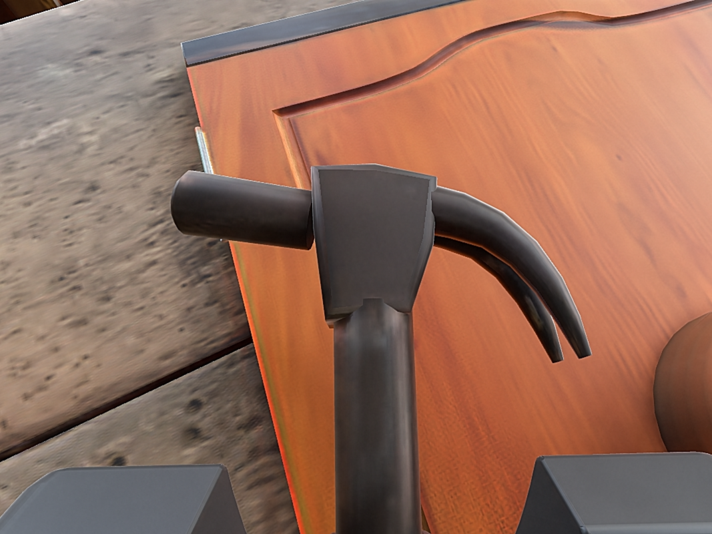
From the camera, how far is pixel column 313, row 429 in centimeters?
20.9
i need the depth for pixel column 145, row 34
Measure in centimeters.
34.1
Taking depth into account, what's the distance between pixel column 313, row 429 and pixel column 145, row 34 in centimeters?
31.1
